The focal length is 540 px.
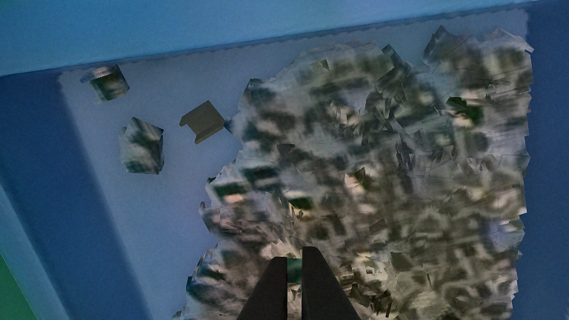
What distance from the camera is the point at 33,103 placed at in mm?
100

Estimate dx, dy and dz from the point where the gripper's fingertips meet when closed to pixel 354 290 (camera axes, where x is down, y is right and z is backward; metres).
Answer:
(0.006, 0.014, -0.009)

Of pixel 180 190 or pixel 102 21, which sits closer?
pixel 102 21

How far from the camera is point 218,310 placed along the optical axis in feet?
0.43

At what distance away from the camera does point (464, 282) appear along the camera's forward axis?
0.12 m

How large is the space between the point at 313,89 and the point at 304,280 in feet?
0.11

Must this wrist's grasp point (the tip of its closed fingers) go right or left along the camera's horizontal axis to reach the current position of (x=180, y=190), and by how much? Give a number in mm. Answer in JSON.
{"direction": "left", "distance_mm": 25}

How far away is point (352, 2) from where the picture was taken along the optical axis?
0.256ft

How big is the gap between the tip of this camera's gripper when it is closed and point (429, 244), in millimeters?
30

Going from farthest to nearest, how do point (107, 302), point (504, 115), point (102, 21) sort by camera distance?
point (107, 302) > point (504, 115) > point (102, 21)

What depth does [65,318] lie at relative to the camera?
0.374ft

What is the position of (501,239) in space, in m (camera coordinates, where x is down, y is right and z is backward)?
(0.017, 0.046, -0.115)

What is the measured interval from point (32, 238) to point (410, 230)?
0.08 meters

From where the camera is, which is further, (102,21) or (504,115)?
(504,115)

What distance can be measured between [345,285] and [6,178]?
0.07 meters

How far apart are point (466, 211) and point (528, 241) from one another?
1.7 cm

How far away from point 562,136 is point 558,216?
0.057ft

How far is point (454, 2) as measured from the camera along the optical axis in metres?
0.08

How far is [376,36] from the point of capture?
98 mm

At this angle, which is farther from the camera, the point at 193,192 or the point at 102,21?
the point at 193,192

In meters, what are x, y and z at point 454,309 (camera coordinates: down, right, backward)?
(0.035, 0.040, -0.126)

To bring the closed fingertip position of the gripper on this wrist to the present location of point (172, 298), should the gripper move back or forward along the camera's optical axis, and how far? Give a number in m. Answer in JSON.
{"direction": "forward", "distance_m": 0.018}

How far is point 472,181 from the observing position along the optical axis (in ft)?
0.35

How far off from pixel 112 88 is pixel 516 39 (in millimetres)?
74

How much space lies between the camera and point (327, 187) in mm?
110

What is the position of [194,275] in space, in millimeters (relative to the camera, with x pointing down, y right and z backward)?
(27, -21, -127)

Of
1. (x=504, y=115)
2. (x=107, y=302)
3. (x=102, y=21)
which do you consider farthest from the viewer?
(x=107, y=302)
